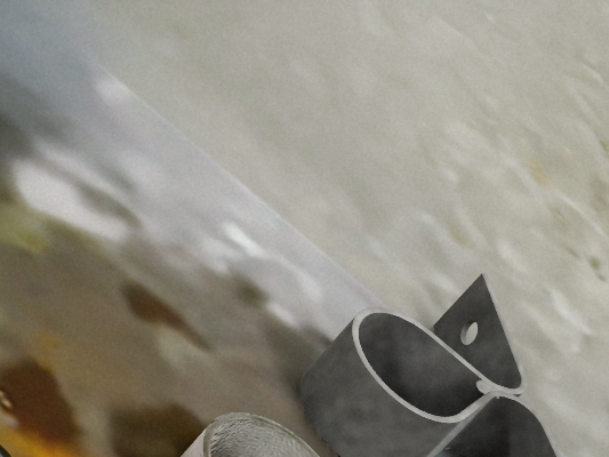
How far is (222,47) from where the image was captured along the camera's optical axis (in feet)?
1.95

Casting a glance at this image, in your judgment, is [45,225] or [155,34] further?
[155,34]

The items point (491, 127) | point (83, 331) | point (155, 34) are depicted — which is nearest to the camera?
point (83, 331)

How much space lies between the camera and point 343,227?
1.836 ft

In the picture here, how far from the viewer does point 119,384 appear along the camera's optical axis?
1.461 feet

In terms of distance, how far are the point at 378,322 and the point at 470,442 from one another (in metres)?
0.04

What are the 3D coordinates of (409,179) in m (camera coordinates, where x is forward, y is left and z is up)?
(0.606, -0.033, 0.015)

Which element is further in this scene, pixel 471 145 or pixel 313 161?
pixel 471 145

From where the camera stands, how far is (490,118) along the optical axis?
26.68 inches

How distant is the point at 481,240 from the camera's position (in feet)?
1.99

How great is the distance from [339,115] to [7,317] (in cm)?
19.6

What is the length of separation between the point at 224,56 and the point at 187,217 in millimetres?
92

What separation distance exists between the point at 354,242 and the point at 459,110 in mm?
125

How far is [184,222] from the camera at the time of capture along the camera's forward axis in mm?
511

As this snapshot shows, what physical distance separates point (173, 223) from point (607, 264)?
19.9cm

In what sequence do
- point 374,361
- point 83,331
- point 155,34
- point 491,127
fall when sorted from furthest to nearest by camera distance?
point 491,127 → point 155,34 → point 374,361 → point 83,331

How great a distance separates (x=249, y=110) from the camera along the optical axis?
57.6cm

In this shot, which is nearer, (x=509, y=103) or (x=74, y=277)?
(x=74, y=277)

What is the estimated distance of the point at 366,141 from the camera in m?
0.61

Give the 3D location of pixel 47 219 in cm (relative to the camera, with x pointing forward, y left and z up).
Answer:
(47.4, 6.3, 0.2)

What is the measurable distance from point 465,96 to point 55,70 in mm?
197

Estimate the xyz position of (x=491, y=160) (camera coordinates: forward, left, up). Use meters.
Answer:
(0.653, -0.064, 0.023)

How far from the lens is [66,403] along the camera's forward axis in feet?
1.41
